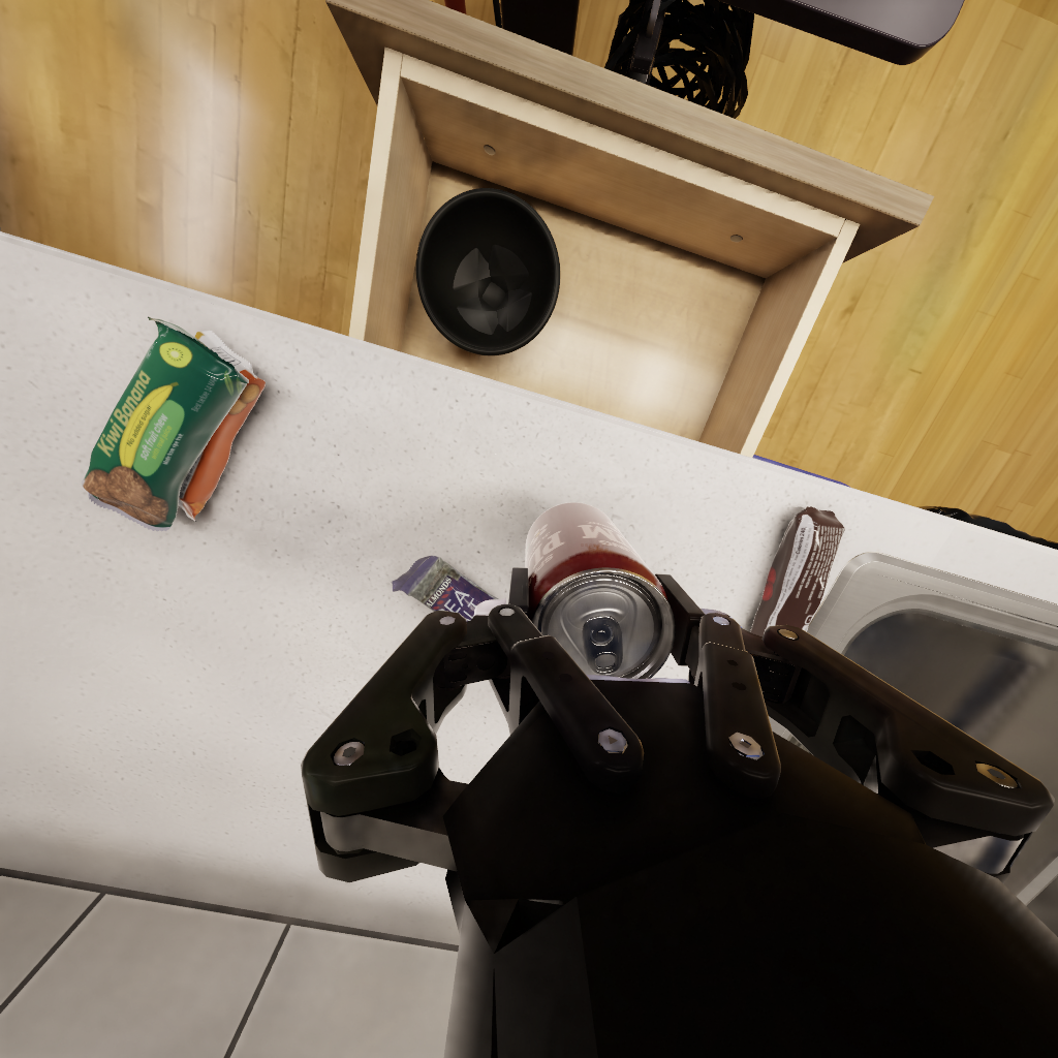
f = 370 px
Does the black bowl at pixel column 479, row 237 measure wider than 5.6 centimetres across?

yes

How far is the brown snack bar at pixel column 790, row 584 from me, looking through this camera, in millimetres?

274 millimetres

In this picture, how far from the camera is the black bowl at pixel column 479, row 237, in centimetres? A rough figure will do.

33 centimetres

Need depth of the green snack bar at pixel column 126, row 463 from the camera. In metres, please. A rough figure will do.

0.22 metres

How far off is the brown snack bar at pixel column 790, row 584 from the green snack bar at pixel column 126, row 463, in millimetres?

450 millimetres

